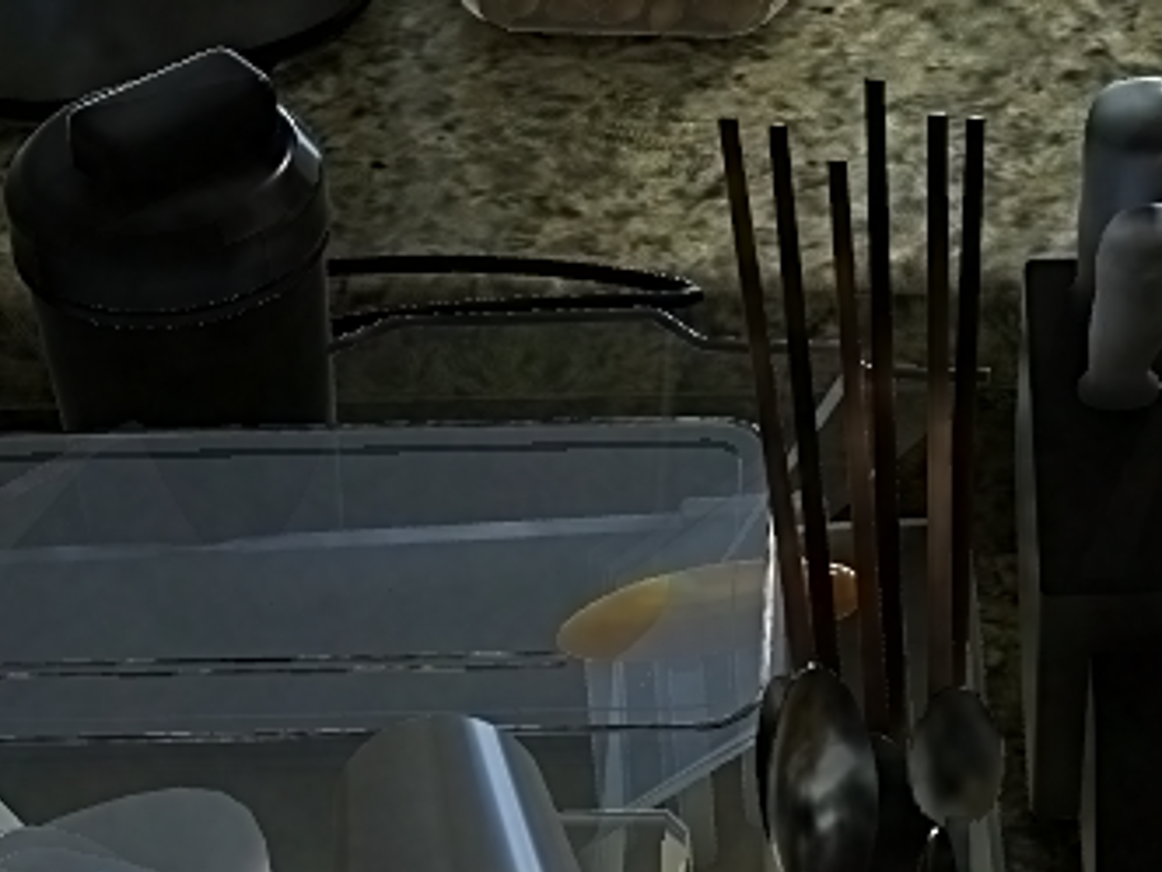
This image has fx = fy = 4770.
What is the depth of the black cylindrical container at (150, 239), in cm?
136.9
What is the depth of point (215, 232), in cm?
135.2
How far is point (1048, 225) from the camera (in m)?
1.498
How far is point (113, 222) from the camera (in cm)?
135.0
